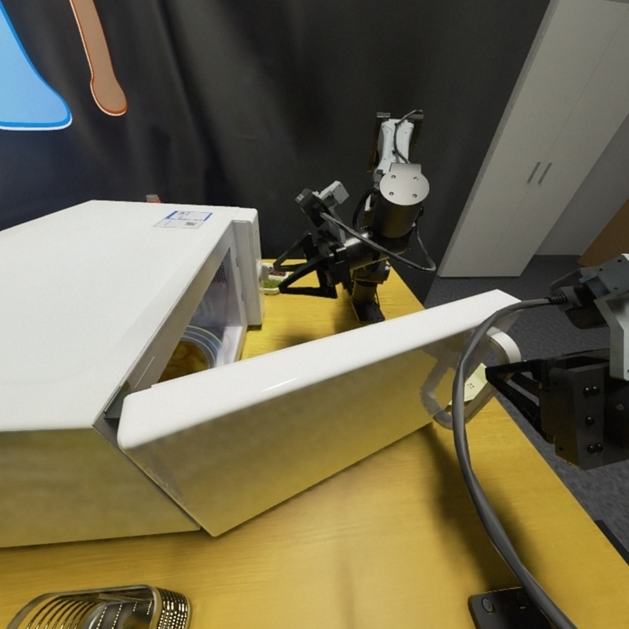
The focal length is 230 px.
**Depth reading at the silver wire basket seen at column 101, row 617?
A. 4 inches B. 8 inches**
B

**From this vantage point, how far off is the point at column 183, row 343?
A. 14 inches B. 24 inches**
A

**Distance of the point at column 314, row 443 from the lens?
A. 12 inches B. 8 inches C. 24 inches D. 17 inches**
B

**How much distance separates the camera from the point at column 553, row 609?
A. 2 inches B. 4 inches C. 3 inches D. 6 inches**
C

**If I'm looking through this camera, how far away is the point at column 453, row 367?
A. 46 inches B. 10 inches C. 21 inches D. 100 inches**
B

